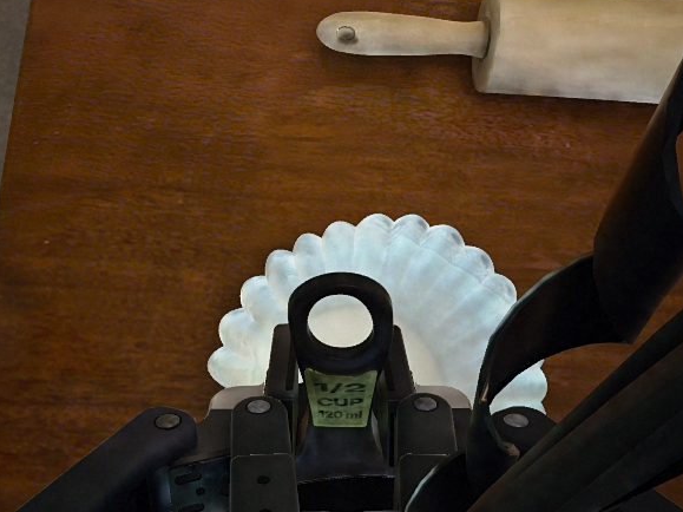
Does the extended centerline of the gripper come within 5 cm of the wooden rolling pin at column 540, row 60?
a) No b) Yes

a

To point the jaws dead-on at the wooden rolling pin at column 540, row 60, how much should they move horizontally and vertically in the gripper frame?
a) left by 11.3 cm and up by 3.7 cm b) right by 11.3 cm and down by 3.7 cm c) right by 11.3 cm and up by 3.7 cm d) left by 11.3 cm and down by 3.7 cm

c

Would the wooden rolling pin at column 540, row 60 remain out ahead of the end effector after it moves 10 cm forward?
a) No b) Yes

b

